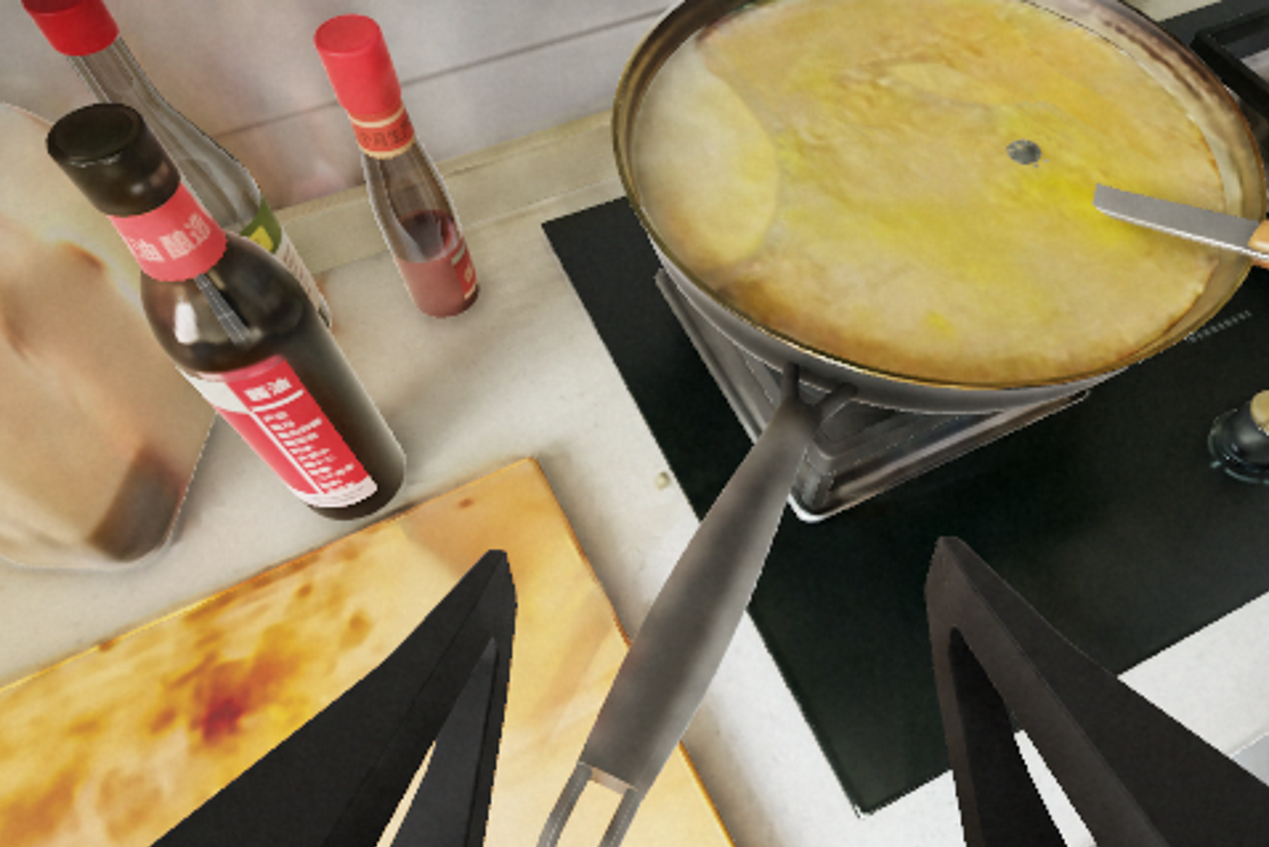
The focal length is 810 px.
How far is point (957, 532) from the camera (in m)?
0.48
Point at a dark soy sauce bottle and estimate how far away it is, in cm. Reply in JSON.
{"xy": [269, 343], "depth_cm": 34.8}
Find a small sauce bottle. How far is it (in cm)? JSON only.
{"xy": [431, 269], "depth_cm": 51.4}
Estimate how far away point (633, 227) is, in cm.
58.9
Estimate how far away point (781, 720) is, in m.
0.43
